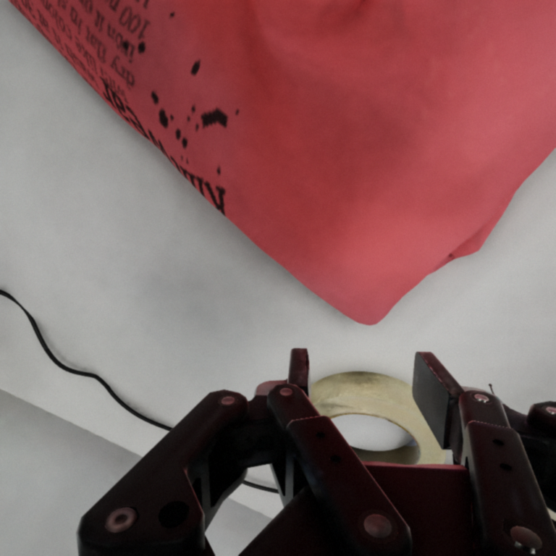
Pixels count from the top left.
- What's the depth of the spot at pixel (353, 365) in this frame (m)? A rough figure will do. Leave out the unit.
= 0.29
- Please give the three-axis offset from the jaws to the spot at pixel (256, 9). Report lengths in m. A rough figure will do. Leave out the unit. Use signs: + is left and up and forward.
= 0.04, 0.15, 0.01
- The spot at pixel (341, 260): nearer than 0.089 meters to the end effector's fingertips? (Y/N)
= Y
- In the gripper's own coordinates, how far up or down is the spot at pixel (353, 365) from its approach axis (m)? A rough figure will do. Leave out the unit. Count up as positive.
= -0.05
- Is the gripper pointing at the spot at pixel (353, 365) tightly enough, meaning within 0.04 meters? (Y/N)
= N
